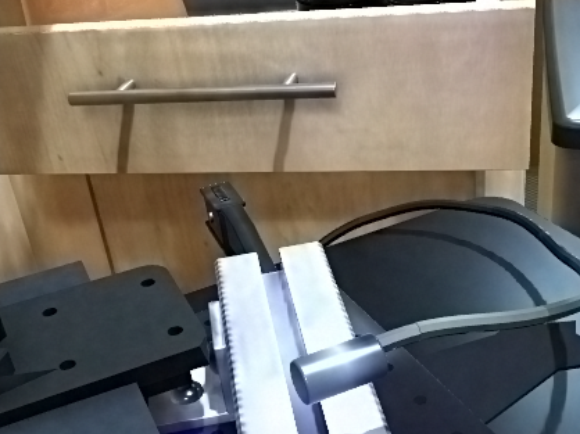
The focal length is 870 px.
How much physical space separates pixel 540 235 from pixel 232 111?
32.4 cm

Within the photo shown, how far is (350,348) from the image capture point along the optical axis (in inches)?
8.98

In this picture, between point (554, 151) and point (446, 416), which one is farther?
point (554, 151)

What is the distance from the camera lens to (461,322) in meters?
0.240

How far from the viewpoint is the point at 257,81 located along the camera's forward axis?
65.2 centimetres

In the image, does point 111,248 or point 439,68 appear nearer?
point 439,68

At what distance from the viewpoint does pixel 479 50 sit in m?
0.605

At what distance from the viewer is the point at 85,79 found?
0.684 m

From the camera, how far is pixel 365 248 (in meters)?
0.472

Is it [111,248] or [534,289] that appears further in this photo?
[111,248]

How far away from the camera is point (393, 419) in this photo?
32.5cm

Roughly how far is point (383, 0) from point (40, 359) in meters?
0.687

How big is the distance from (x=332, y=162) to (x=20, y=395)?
0.409 m

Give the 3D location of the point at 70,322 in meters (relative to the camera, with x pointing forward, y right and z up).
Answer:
(0.332, -0.084, -0.041)

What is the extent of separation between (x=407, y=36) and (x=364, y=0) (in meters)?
0.302

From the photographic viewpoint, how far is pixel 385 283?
43.8cm

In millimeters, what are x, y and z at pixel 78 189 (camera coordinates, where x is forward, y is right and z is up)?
(978, -235, 29)
